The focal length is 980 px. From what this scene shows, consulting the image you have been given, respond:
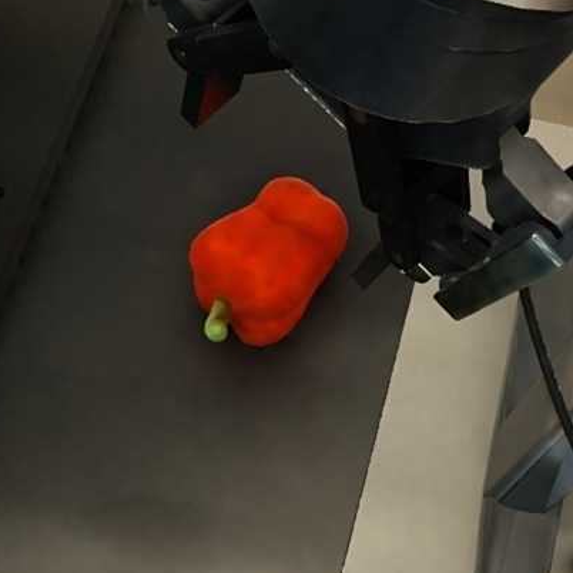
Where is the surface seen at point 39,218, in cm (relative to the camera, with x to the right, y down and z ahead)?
(-10.3, -2.7, 42.6)

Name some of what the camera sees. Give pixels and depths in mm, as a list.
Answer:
- red bell pepper (243, 264): 370 mm

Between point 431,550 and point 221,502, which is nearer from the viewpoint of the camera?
point 221,502

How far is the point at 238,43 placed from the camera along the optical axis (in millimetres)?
248

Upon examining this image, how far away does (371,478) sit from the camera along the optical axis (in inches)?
43.41

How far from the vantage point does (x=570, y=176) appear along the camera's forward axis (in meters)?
0.242

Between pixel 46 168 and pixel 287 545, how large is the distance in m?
0.186

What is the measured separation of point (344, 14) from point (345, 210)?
25.5 cm

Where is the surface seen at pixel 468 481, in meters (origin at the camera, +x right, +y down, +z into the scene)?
(0.208, 0.223, 1.102)

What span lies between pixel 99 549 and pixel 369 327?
0.454 feet

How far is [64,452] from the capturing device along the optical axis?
38.1cm

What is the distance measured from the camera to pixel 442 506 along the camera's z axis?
3.572 feet

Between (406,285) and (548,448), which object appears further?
(548,448)

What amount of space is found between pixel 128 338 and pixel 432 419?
0.779 meters

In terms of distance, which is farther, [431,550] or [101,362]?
[431,550]

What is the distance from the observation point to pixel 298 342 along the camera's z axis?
40.3 cm

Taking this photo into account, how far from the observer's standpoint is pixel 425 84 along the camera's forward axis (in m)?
0.187

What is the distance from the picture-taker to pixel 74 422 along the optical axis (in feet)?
1.269
